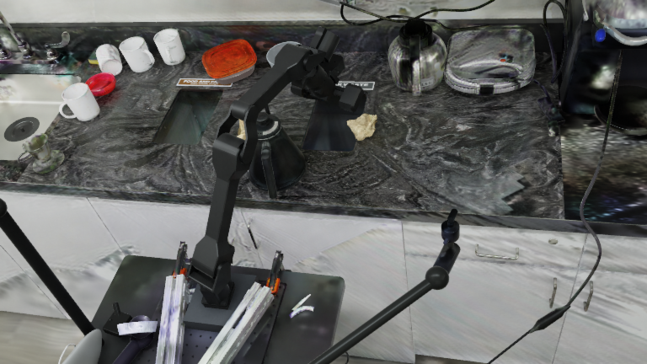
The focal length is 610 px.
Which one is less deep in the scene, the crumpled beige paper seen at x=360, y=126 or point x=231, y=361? Point x=231, y=361
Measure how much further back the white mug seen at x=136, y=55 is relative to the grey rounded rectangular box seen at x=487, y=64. Around 1 ft
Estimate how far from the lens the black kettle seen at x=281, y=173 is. Around 5 ft
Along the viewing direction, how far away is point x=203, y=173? Around 5 ft
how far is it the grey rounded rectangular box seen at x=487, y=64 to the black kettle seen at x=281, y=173 Around 2 ft
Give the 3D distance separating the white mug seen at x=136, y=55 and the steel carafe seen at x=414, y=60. Around 3 ft
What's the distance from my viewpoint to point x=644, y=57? Around 5 ft
